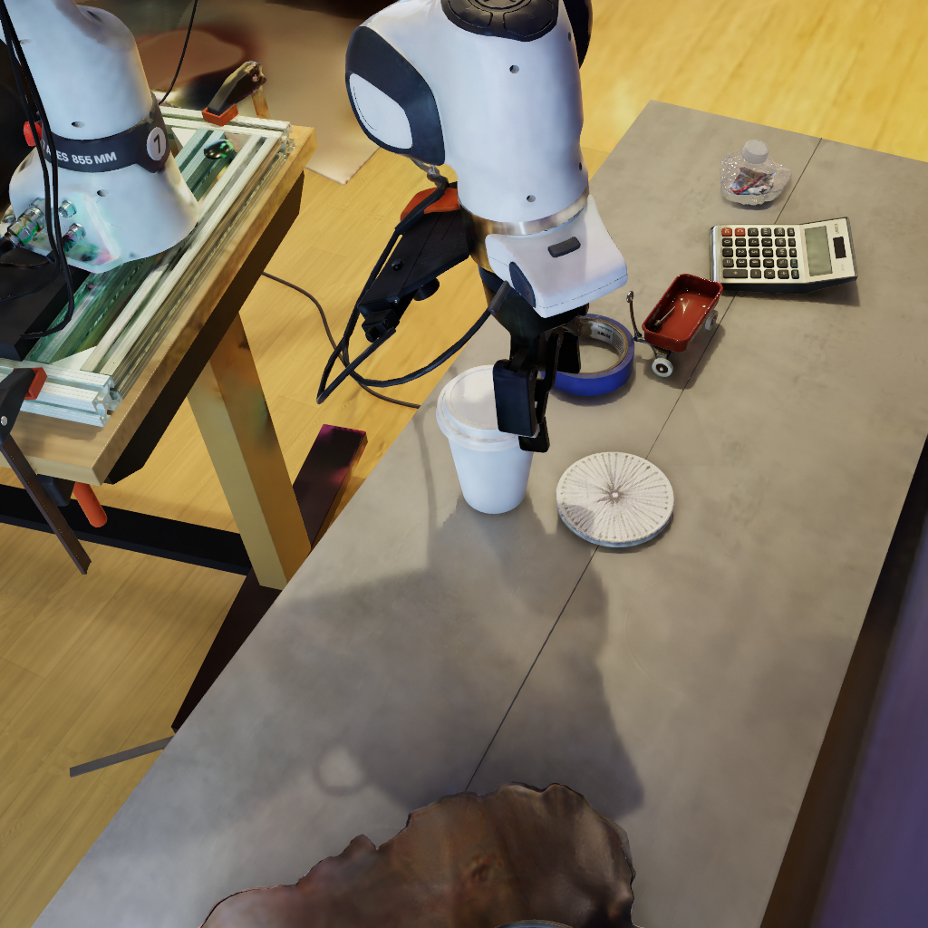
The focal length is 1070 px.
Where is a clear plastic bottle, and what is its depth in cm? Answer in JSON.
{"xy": [734, 169], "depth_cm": 121.0}
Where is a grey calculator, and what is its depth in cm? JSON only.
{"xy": [753, 260], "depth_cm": 113.7}
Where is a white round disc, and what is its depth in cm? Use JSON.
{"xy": [607, 488], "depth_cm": 95.4}
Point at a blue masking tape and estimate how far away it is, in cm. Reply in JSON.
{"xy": [607, 334], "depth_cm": 108.2}
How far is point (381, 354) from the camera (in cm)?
219.8
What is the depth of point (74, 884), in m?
0.76
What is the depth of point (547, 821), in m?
0.72
